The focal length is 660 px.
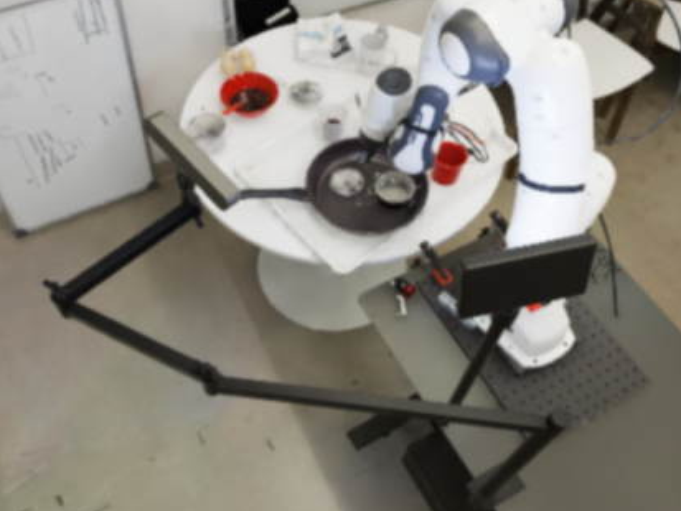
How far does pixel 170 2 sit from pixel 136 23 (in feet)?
0.42

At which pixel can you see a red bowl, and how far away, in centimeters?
(243, 79), 189.3 centimeters

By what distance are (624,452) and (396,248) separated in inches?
26.68

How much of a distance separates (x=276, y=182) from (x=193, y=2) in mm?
784

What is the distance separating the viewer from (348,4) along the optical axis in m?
2.40

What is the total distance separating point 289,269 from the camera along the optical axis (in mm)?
2447

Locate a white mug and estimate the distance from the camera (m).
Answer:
(371, 43), 1.972 m

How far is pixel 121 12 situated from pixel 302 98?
0.62 m

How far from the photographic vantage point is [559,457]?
1293mm

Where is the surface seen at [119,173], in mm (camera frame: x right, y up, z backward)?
(-843, 310, -2494)

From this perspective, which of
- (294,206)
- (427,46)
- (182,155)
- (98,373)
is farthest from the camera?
(98,373)

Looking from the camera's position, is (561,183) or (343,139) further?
(343,139)

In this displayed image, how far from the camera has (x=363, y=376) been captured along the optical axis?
7.352 feet

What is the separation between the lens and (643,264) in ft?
8.42

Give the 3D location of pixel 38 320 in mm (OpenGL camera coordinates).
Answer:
(-1069, -231, -2286)

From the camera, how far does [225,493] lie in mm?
1996

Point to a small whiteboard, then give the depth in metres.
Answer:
(30,71), 1.994 metres

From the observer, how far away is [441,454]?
1.82 m

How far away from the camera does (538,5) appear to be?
96.8 centimetres

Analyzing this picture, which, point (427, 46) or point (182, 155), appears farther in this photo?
point (427, 46)
